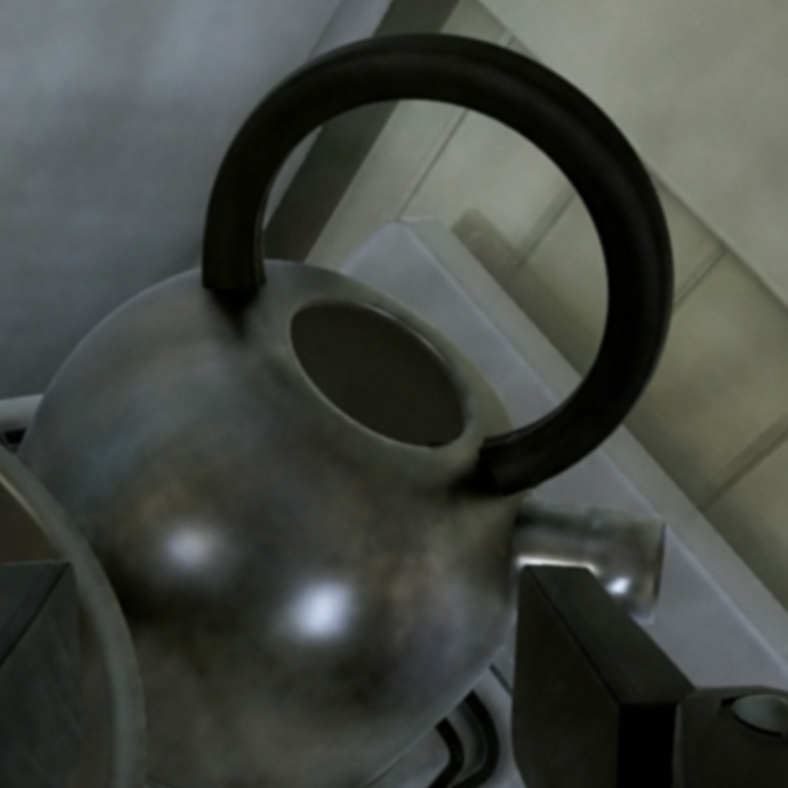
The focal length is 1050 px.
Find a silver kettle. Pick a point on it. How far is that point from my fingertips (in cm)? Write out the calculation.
Where the fingertips would meet: pixel (295, 651), depth ~ 11.5 cm
Silver kettle: pixel (264, 491), depth ~ 29.7 cm
Ahead = object depth - fingertip depth = 29.7 - 11.5 = 18.2 cm
Right of the fingertips ~ -0.9 cm
Down from the fingertips ~ -1.8 cm
Total distance = sqrt(ahead**2 + right**2 + down**2) = sqrt(18.2**2 + (-0.9)**2 + (-1.8)**2) = 18.3 cm
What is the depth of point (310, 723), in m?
0.32
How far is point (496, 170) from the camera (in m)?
0.59
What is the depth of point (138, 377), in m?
0.32
